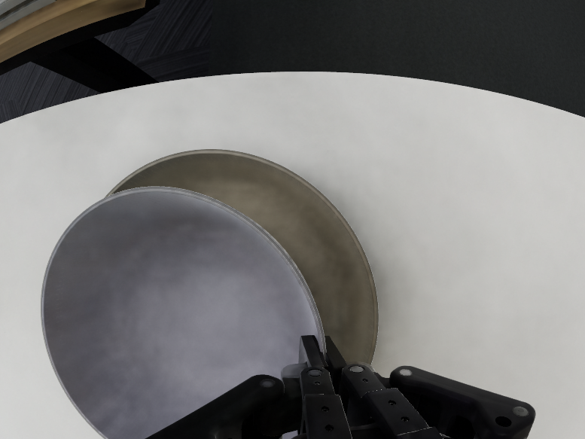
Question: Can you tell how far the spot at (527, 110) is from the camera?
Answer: 22.4 centimetres.

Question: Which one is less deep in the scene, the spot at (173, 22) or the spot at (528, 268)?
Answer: The spot at (528, 268).

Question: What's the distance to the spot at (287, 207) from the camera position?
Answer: 23.1 centimetres.

